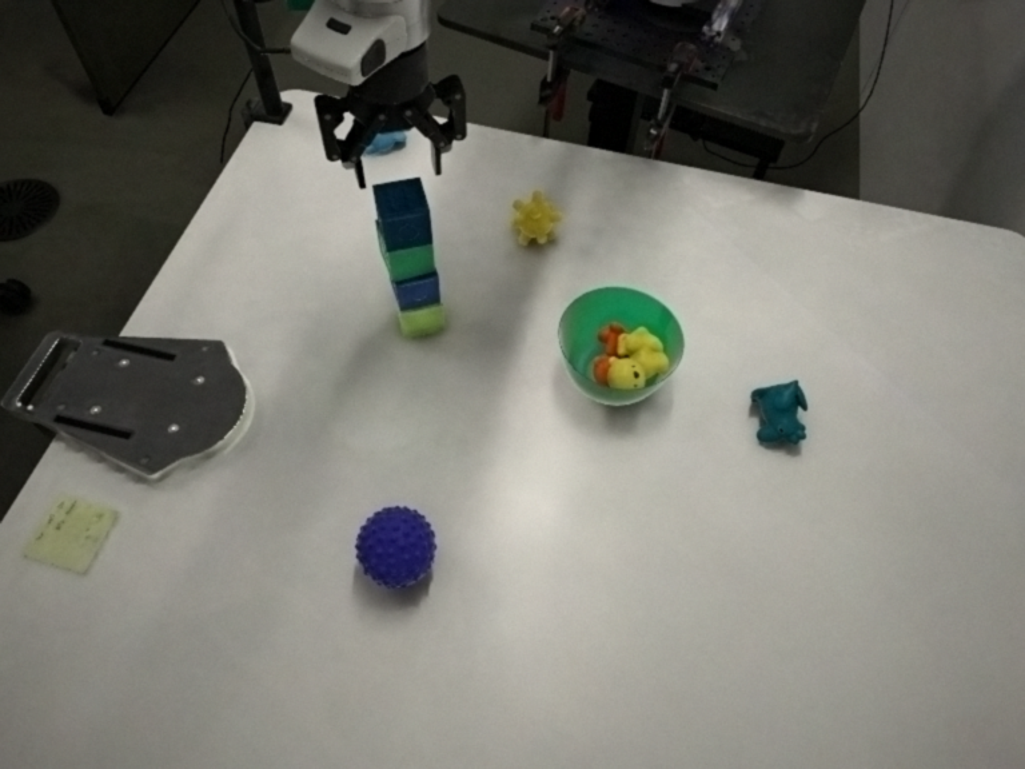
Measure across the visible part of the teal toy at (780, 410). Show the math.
Physical size ~ 6.8 cm
Opposite edges: (776, 384), (785, 440)
Apparent size = sqrt((785 - 776)**2 + (440 - 384)**2) = 57 px
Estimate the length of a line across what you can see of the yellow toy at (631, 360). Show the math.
Physical size ~ 7.3 cm
Opposite edges: (608, 369), (663, 349)
Apparent size = sqrt((663 - 608)**2 + (369 - 349)**2) = 59 px
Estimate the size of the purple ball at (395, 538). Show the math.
Physical size ~ 8.2 cm
Opposite edges: (395, 506), (395, 587)
Apparent size = 587 - 506 = 81 px
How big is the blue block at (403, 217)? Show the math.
Physical size ~ 7.5 cm
Opposite edges: (397, 180), (409, 248)
Apparent size = sqrt((409 - 397)**2 + (248 - 180)**2) = 69 px
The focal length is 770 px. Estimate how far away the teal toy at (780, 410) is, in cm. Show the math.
Depth = focal length * physical size / apparent size = 770 * 6.8 / 57 = 91.9 cm
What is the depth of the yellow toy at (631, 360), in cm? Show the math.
Depth = focal length * physical size / apparent size = 770 * 7.3 / 59 = 95.3 cm
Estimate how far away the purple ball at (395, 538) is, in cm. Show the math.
Depth = focal length * physical size / apparent size = 770 * 8.2 / 81 = 78.0 cm
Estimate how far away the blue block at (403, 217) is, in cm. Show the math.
Depth = focal length * physical size / apparent size = 770 * 7.5 / 69 = 83.7 cm
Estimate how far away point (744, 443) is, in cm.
94.6
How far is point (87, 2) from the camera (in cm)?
194.0
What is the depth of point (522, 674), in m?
0.792
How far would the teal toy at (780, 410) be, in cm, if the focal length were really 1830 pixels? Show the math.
Depth = focal length * physical size / apparent size = 1830 * 6.8 / 57 = 218.3 cm
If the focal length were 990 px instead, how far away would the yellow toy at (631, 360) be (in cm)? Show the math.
Depth = focal length * physical size / apparent size = 990 * 7.3 / 59 = 122.5 cm
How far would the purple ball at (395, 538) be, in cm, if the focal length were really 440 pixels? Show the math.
Depth = focal length * physical size / apparent size = 440 * 8.2 / 81 = 44.5 cm
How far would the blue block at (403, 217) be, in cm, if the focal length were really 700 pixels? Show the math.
Depth = focal length * physical size / apparent size = 700 * 7.5 / 69 = 76.1 cm
